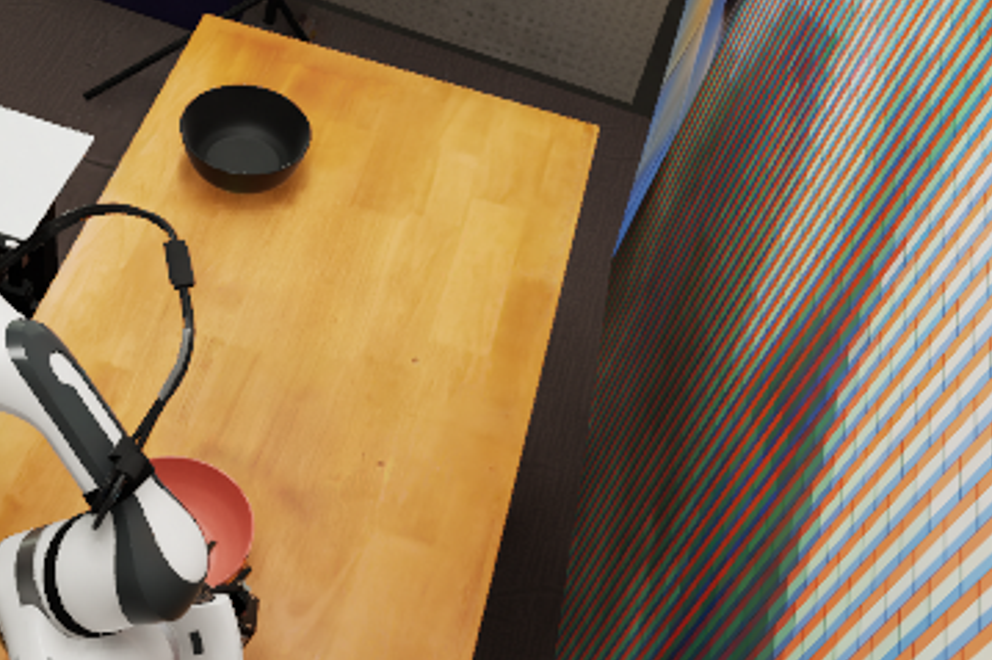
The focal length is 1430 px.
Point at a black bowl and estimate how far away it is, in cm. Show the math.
Pixel: (230, 131)
Endpoints: (183, 139), (311, 139)
Apparent size = 311 − 183 = 128 px
Physical size ≈ 16.7 cm
Depth = focal length × physical size ÷ apparent size = 1430 × 16.7 ÷ 128 = 186.6 cm
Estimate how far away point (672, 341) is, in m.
2.144
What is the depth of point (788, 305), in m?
1.594
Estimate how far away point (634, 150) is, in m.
3.129
